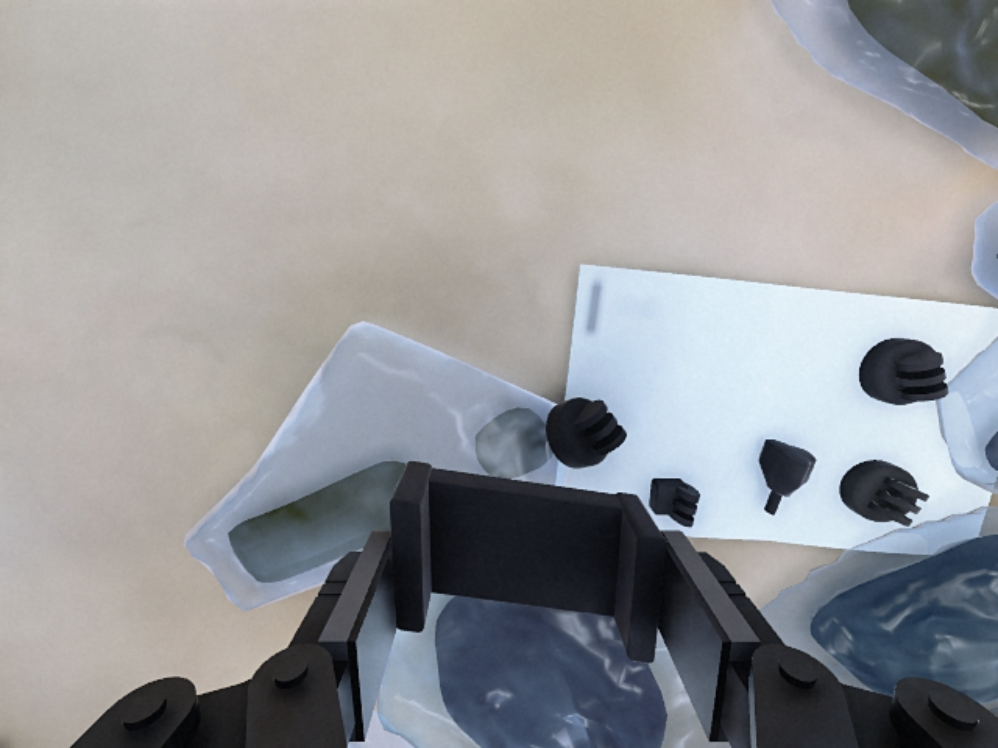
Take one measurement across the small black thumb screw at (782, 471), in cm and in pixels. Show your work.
Physical span ≈ 3.1 cm
Opposite edges: (767, 512), (792, 445)
Apparent span = sqrt((792 - 767)^2 + (512 - 445)^2) = 72 px
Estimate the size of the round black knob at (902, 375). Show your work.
Physical span ≈ 2.7 cm
Opposite edges: (896, 338), (907, 404)
Apparent span = sqrt((907 - 896)^2 + (404 - 338)^2) = 67 px
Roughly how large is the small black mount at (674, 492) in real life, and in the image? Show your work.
Physical span ≈ 1.6 cm
Opposite edges: (669, 516), (678, 478)
Apparent span = sqrt((678 - 669)^2 + (516 - 478)^2) = 39 px
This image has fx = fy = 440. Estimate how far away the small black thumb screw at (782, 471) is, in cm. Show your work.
Depth = focal length * physical span / apparent span = 440 * 3.1 / 72 = 18.9 cm
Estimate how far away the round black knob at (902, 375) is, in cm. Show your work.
Depth = focal length * physical span / apparent span = 440 * 2.7 / 67 = 17.7 cm
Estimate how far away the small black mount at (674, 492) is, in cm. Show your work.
Depth = focal length * physical span / apparent span = 440 * 1.6 / 39 = 18.1 cm
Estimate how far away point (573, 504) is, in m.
0.114
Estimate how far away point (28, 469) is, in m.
0.188
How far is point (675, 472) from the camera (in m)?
0.190
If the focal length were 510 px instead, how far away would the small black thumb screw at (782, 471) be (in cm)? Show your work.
Depth = focal length * physical span / apparent span = 510 * 3.1 / 72 = 22.0 cm
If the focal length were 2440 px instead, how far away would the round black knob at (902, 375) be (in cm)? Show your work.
Depth = focal length * physical span / apparent span = 2440 * 2.7 / 67 = 98.3 cm
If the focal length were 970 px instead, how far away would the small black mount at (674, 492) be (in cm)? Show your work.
Depth = focal length * physical span / apparent span = 970 * 1.6 / 39 = 39.8 cm
